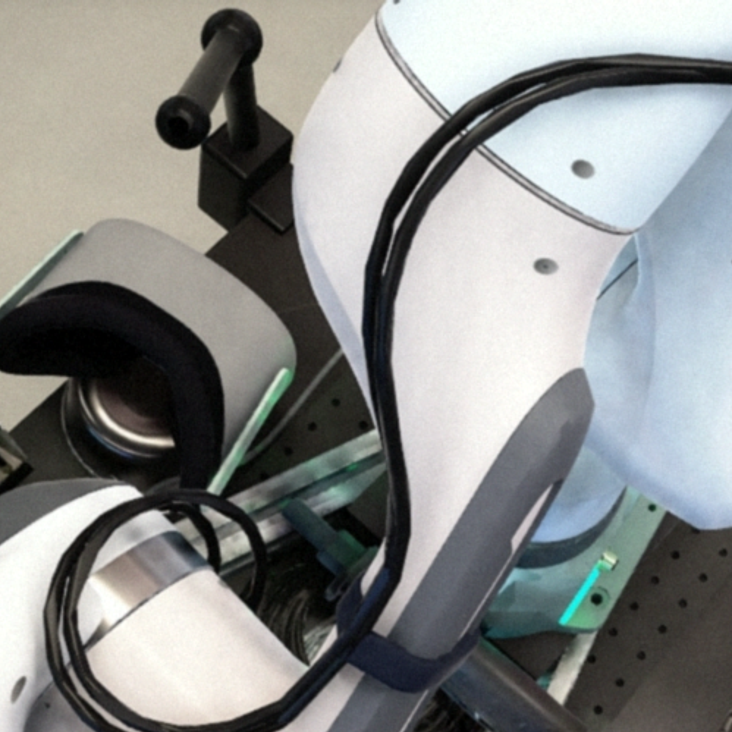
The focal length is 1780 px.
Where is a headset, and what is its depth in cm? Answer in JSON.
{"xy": [129, 280], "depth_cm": 112.5}
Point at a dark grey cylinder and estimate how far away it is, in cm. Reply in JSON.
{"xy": [499, 694], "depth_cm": 113.2}
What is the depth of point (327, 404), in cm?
126.2
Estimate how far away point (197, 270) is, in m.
1.137
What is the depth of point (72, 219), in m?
2.062
